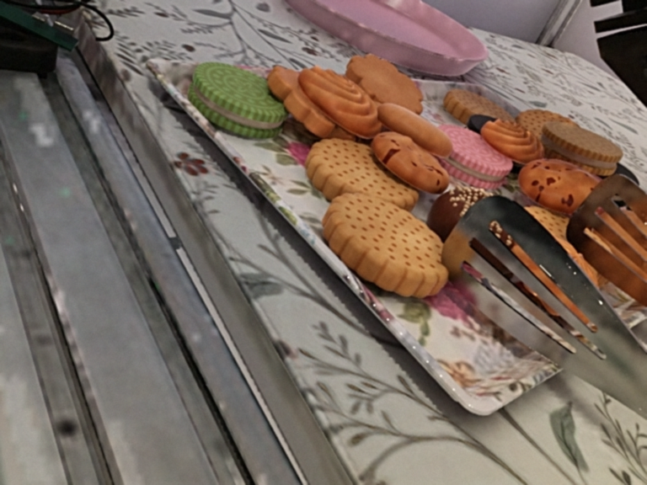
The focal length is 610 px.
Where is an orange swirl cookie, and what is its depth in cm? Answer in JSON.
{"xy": [339, 97], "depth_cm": 27.1}
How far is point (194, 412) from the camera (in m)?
0.159
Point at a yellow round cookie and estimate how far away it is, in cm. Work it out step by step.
Position in the image: (401, 244)
Edge pixels: (325, 213), (448, 278)
Span in pixels = √((448 - 325)² + (278 - 213)²) = 139 px
Real span ≈ 4.9 cm
Distance from the camera = focal length × real span / span in pixels = 610 × 4.9 / 139 = 21.5 cm
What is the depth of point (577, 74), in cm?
71.9
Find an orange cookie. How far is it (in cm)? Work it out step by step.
Position in the image: (421, 173)
Edge pixels: (375, 135), (446, 189)
Span in pixels = √((446 - 375)² + (189 - 135)²) = 89 px
Real span ≈ 4.0 cm
Distance from the camera = focal length × real span / span in pixels = 610 × 4.0 / 89 = 27.4 cm
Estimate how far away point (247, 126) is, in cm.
26.3
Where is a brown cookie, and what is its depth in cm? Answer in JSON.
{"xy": [564, 181], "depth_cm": 30.4}
